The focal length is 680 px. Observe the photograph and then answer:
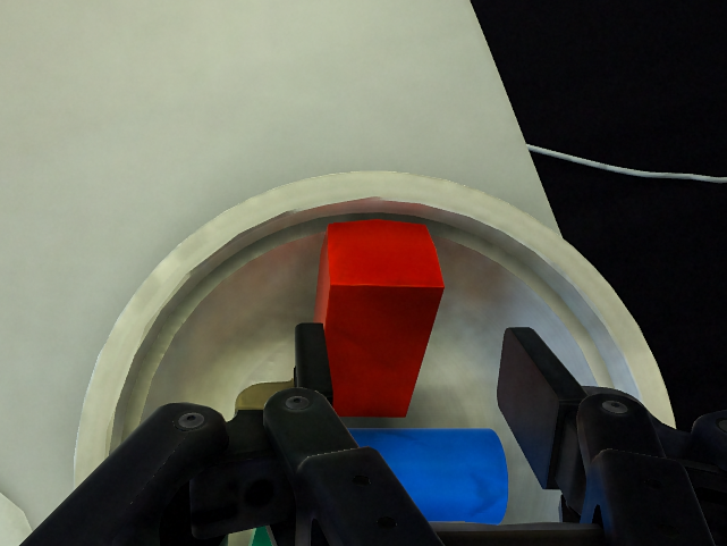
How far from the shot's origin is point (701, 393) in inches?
41.55

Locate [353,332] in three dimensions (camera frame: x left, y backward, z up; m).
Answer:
(0.003, -0.183, -0.016)

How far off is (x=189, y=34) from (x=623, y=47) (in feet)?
3.454

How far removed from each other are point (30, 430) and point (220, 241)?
102 mm

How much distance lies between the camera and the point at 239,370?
0.224 m

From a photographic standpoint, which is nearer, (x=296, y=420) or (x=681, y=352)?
(x=296, y=420)

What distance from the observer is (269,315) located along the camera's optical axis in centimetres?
22.5

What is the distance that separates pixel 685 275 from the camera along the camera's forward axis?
3.569ft

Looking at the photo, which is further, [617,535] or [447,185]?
[447,185]

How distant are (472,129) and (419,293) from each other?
0.106 m

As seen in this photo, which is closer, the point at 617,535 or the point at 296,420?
the point at 617,535

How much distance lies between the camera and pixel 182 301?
18.2 centimetres

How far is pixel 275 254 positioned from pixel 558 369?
0.085 m

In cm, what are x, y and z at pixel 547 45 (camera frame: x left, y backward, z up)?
(-29.0, -112.8, 36.1)

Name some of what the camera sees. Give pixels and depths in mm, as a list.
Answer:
- red block (372, 283): 171 mm

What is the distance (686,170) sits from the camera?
112.1 centimetres

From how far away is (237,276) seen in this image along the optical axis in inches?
7.50

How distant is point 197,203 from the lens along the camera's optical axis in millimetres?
239
